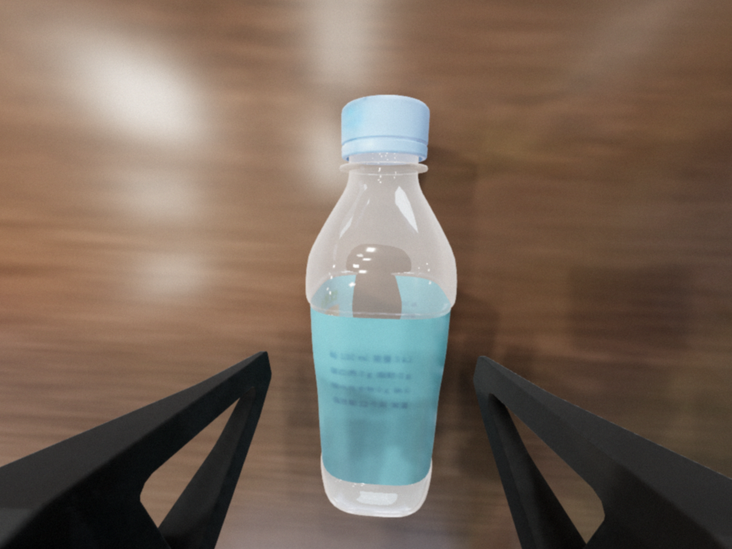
1. Based on this photo, what's the distance between the clear water bottle located at (389, 340) and pixel (58, 532) (cm)?
7.5
2. I want the one farther from the camera, pixel (135, 420) or pixel (434, 339).
pixel (434, 339)
3. How far is the clear water bottle located at (389, 340) from where the picture was taken (cm)?
8.7
4. Could you work out the distance between pixel (434, 339) and pixel (349, 428) (cm)?
4.9
5. depth from camera for pixel (424, 109)
I need it in cm.
8.6
